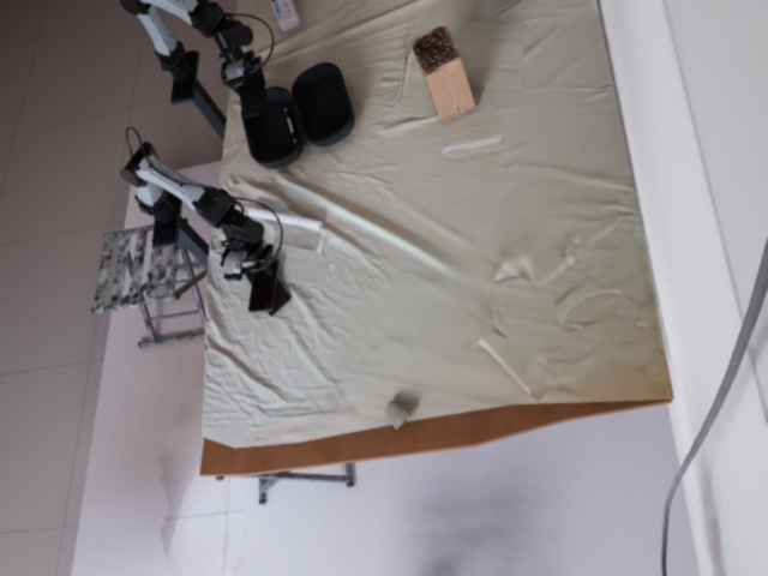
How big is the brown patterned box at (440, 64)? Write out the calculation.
Real span ≈ 25.0 cm
Edge pixels: (428, 31), (459, 115)
Span in pixels = sqrt((459 - 428)^2 + (115 - 31)^2) = 90 px
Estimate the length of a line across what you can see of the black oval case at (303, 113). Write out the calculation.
Real span ≈ 34.4 cm
Edge pixels: (247, 140), (348, 93)
Span in pixels = sqrt((348 - 247)^2 + (140 - 93)^2) = 111 px
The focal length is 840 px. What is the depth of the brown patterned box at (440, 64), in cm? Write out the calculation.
Distance from the camera = focal length * real span / span in pixels = 840 * 25.0 / 90 = 233.3 cm
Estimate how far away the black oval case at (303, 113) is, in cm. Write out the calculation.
Distance from the camera = focal length * real span / span in pixels = 840 * 34.4 / 111 = 260.3 cm
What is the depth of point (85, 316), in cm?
318.8
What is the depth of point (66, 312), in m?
3.225
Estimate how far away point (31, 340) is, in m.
3.215
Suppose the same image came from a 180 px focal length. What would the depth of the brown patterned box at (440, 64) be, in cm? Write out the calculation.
Distance from the camera = focal length * real span / span in pixels = 180 * 25.0 / 90 = 50.0 cm
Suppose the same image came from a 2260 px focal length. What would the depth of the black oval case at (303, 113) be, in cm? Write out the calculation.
Distance from the camera = focal length * real span / span in pixels = 2260 * 34.4 / 111 = 700.4 cm
